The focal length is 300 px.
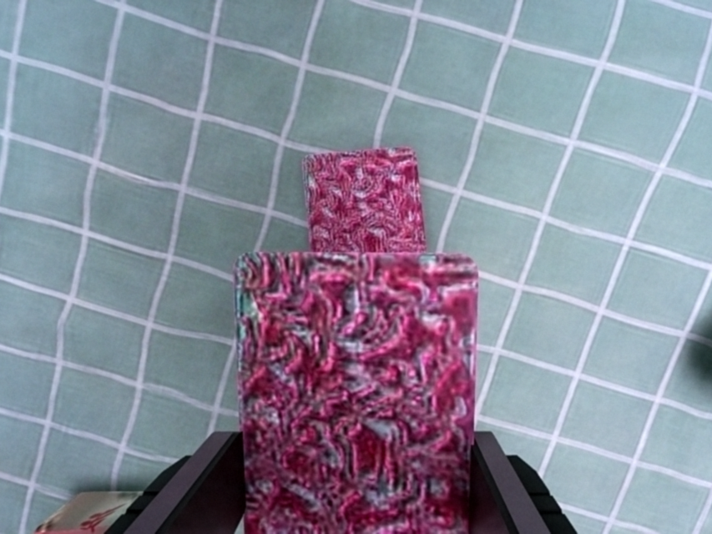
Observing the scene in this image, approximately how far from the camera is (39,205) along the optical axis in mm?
179

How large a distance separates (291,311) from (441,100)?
13.2cm

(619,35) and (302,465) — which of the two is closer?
(302,465)

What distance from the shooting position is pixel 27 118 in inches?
6.73

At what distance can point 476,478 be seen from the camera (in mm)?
63

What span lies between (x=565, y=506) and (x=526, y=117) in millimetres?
217

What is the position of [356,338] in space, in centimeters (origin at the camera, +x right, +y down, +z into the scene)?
(0.1, 1.7, 7.1)

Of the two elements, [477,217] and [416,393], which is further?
[477,217]

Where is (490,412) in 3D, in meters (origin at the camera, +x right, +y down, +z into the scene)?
(0.076, 0.081, 0.162)

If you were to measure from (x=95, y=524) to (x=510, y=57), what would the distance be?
31.1 centimetres

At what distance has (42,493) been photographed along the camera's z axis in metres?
0.20

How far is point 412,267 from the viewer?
67mm

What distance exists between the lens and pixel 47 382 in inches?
7.49

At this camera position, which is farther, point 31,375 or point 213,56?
point 31,375

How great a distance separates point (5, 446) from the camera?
195 millimetres

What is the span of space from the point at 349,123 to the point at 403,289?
11.8 centimetres

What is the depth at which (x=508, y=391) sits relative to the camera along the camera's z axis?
160mm
